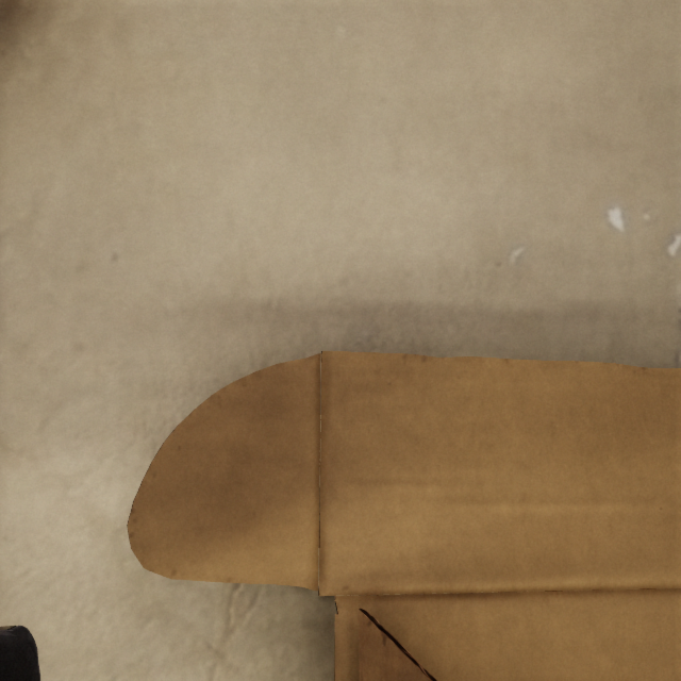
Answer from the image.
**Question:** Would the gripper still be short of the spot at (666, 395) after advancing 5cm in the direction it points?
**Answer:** Yes

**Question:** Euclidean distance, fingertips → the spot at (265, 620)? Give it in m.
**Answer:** 0.111m

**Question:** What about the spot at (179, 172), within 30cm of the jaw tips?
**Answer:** Yes

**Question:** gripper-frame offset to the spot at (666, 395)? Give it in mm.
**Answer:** 72mm to the right, 20mm down, 83mm forward

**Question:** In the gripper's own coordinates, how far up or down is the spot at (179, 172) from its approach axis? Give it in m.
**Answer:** 0.020m up

